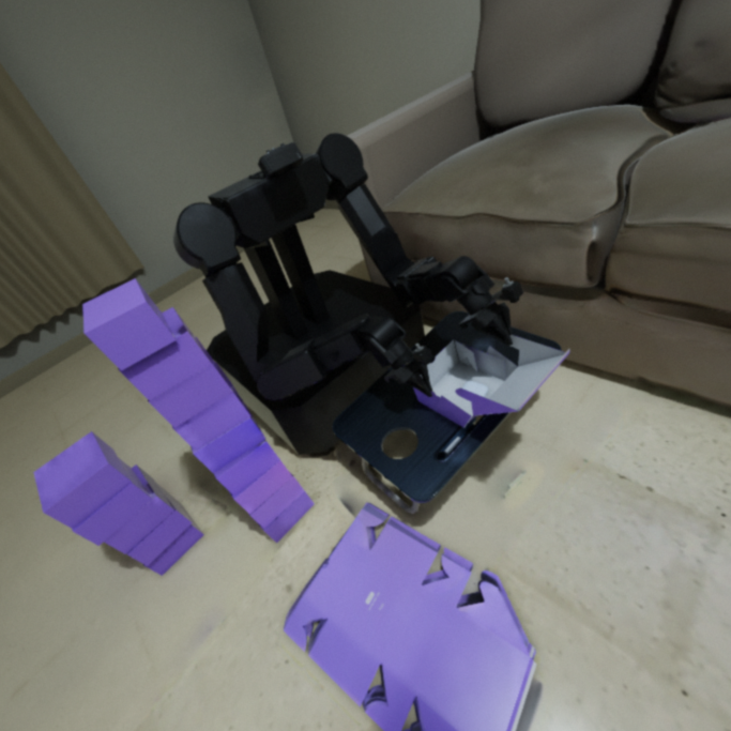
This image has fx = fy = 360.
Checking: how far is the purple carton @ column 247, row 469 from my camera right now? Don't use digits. Seven hundred seventy-two millimetres.
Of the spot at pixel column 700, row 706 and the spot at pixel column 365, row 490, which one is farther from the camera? The spot at pixel column 365, row 490.
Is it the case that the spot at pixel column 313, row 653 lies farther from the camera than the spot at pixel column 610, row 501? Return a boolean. False
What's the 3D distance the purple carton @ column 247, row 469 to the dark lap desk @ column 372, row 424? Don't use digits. Three hundred seventeen millimetres.
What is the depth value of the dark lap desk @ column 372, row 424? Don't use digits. Eight hundred ninety-seven millimetres.
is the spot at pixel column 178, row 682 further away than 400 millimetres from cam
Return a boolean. True
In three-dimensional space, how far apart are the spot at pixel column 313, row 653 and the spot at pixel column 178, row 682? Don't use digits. Three hundred sixteen millimetres.
